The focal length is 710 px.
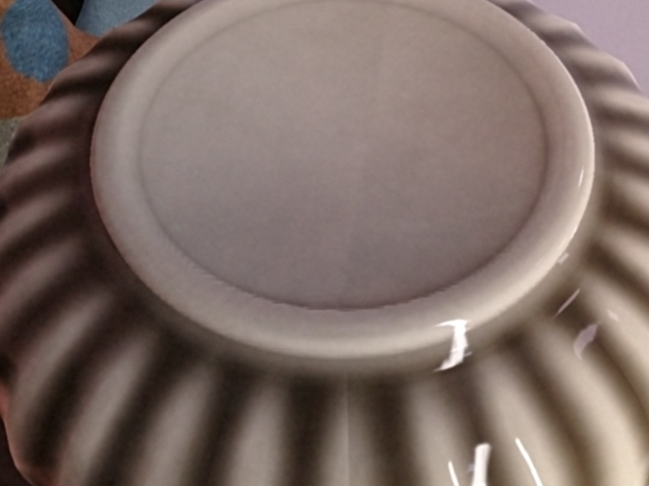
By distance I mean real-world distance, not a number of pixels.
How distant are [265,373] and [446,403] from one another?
17 millimetres

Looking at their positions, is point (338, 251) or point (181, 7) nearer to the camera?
point (338, 251)

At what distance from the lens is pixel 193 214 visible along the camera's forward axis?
0.076 metres

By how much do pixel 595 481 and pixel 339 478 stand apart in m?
0.026

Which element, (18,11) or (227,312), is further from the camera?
(18,11)

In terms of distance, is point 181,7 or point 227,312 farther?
point 181,7

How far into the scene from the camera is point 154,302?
7.1cm

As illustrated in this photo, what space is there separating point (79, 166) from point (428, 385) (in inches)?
1.83

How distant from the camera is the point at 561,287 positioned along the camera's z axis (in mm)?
71

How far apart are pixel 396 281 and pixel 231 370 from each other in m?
0.018

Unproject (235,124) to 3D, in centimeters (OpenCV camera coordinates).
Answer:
(-1.0, -1.4, 8.3)

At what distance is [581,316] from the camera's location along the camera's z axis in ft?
0.230

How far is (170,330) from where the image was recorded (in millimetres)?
70

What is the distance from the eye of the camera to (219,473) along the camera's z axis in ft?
0.216

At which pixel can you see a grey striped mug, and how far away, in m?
(497, 301), 0.067 m

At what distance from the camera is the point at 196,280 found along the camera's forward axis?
0.069 m

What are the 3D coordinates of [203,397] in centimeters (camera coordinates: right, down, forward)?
(-1.1, 1.5, 6.7)

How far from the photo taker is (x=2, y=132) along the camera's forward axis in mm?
342
